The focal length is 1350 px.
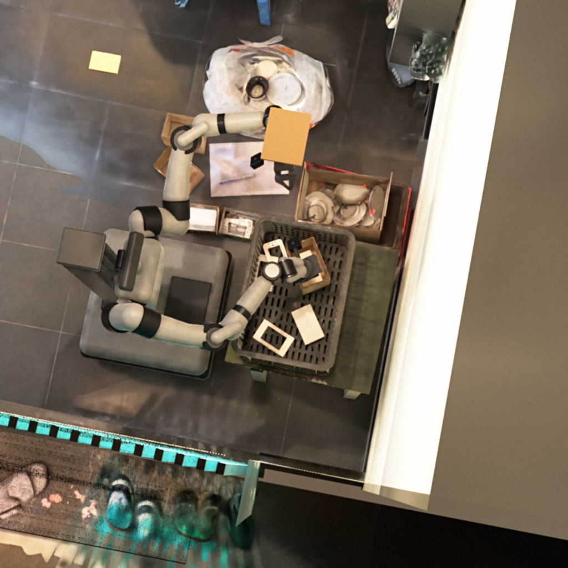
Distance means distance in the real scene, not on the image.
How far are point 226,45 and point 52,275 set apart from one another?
1114 millimetres

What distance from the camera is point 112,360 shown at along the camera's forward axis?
5.002 metres

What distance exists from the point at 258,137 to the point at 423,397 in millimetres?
2459

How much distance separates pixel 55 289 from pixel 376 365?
49.20 inches

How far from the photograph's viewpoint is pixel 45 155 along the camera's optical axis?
205.28 inches

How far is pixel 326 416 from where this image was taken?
16.593ft

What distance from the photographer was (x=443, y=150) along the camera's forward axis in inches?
152.69

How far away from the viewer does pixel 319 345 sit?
4576 millimetres

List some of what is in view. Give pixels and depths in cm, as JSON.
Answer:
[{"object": "downlight", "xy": [347, 192], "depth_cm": 487.7}, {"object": "black plastic crate", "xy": [321, 233], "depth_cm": 446.8}, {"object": "white plate", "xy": [308, 319], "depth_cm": 453.7}]

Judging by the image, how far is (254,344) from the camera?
454.6 cm

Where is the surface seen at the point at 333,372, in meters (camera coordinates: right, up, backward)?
(0.167, -0.298, -4.563)

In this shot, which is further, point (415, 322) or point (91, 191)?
point (91, 191)

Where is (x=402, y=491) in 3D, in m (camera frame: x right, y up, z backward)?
(0.261, -0.458, -2.985)

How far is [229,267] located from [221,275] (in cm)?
9.8

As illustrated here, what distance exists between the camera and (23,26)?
528.6cm

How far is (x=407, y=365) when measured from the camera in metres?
3.654

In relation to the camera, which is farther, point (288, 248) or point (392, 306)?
point (392, 306)

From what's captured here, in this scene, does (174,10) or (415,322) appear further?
(174,10)
